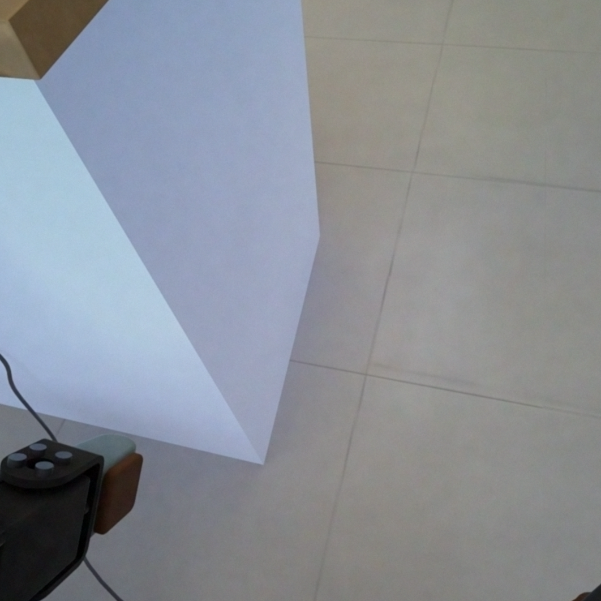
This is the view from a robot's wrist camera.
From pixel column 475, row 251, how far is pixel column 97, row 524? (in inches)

About 45 in.

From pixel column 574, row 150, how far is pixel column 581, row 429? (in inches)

About 30 in.

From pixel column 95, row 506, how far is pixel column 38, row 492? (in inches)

About 1 in.

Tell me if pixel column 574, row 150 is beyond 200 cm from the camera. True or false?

False.

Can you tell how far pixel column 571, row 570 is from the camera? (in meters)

Around 0.80 m.

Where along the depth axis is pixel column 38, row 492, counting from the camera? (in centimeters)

About 12 cm from the camera.

